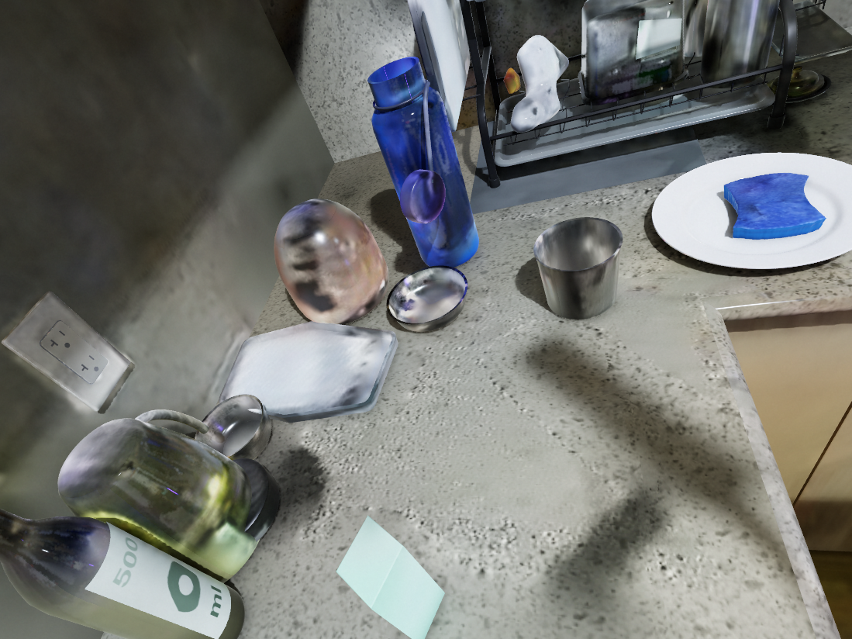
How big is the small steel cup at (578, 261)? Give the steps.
Real size ≈ 11.9 cm
Edges: (578, 218), (578, 319)
Size in the image = 319 − 218 = 101 px
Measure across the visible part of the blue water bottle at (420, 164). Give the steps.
Real size ≈ 9.1 cm
Edges: (389, 173), (457, 154)
Size in the image = √((457 − 389)² + (173 − 154)²) = 71 px
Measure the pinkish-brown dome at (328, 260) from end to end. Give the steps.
Real size ≈ 17.8 cm
Edges: (297, 204), (360, 318)
Size in the image = √((360 − 297)² + (318 − 204)²) = 130 px
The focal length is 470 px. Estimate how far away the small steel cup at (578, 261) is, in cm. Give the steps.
Distance = focal length × real size / size in the image = 470 × 11.9 / 101 = 55.4 cm
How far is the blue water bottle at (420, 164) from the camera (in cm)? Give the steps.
Distance = focal length × real size / size in the image = 470 × 9.1 / 71 = 60.2 cm
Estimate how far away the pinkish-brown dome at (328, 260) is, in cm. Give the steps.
Distance = focal length × real size / size in the image = 470 × 17.8 / 130 = 64.4 cm
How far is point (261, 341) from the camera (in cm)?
73.6
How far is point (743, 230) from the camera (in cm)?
54.3
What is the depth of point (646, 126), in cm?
71.9
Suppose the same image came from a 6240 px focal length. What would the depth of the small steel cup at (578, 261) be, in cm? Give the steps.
Distance = focal length × real size / size in the image = 6240 × 11.9 / 101 = 735.2 cm
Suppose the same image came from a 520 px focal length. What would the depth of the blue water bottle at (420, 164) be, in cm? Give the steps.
Distance = focal length × real size / size in the image = 520 × 9.1 / 71 = 66.6 cm
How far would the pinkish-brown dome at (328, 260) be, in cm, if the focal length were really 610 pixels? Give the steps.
Distance = focal length × real size / size in the image = 610 × 17.8 / 130 = 83.5 cm
